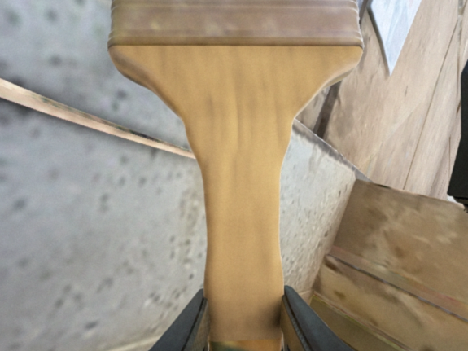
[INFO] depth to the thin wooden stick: 0.118 meters
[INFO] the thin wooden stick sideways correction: left 0.094 meters
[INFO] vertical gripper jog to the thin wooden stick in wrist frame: up 0.066 meters
